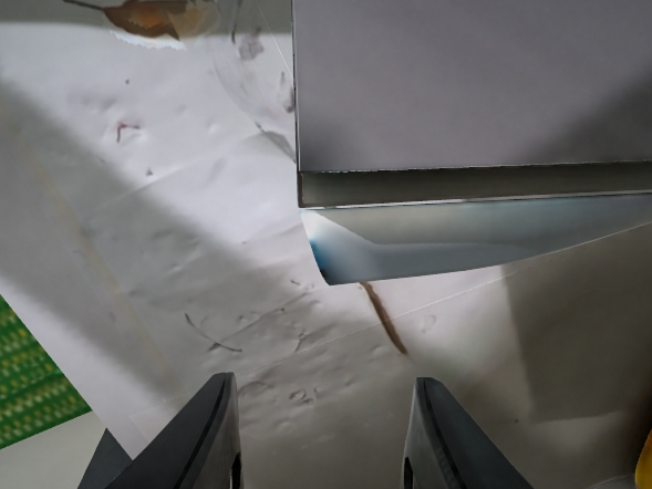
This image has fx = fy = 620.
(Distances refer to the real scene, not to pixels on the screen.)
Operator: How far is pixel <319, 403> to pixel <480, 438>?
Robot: About 0.21 m, straight-line.
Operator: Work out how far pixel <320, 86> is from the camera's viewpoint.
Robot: It's roughly 0.09 m from the lens.
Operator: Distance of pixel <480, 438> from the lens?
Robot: Roughly 0.08 m.
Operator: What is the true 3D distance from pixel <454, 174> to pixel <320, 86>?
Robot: roughly 0.03 m
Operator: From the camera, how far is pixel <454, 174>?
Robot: It's about 0.10 m away.
